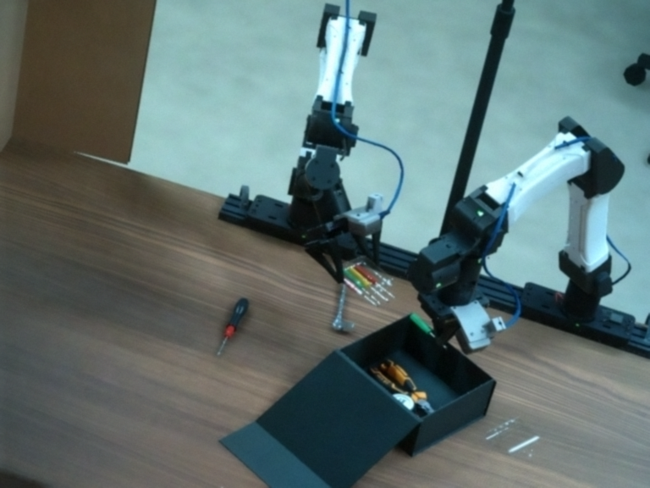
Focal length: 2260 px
What is the Euclidean distance between the spot at pixel (535,168) and the spot at pixel (311,403), in meters? Reply in plain English.
They're about 0.51 meters apart.

What distance separates the spot at pixel (311,403) from the camera, in meters? Reply in plain English.
It's 3.58 meters away.

depth from camera for the spot at pixel (535,168)
Measure in meters. Reply in plain English.
About 3.52 meters.

In this picture, how far from the camera is the spot at pixel (513,457), in meters? Reply in plain English.
The camera is 3.63 meters from the spot at pixel (513,457).

I want to know how far the spot at pixel (90,404) is from the camera. Measure in meters. Reply in plain English.
Around 3.54 meters.

Find the depth of the spot at pixel (9,121). Measure in meters. Reply in plain English.
Depth: 4.00 meters.

